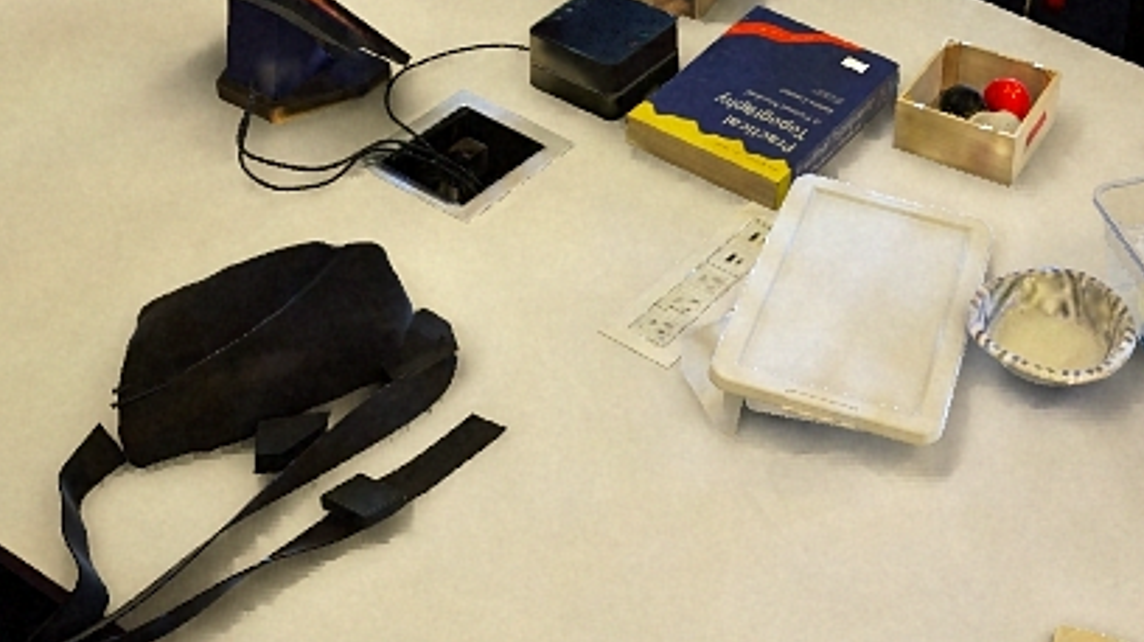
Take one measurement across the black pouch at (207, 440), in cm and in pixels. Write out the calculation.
Actual size ≈ 35.3 cm
Endpoints: (61, 518), (442, 318)
Size in pixels = √((442 − 61)² + (518 − 318)²) = 430 px
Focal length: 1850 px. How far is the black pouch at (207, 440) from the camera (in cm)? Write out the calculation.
Depth = focal length × actual size ÷ size in pixels = 1850 × 35.3 ÷ 430 = 151.9 cm
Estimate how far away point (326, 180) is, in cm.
183.2
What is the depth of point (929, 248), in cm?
175.7
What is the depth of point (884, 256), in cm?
173.4
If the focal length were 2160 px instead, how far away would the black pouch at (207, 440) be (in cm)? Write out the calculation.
Depth = focal length × actual size ÷ size in pixels = 2160 × 35.3 ÷ 430 = 177.3 cm
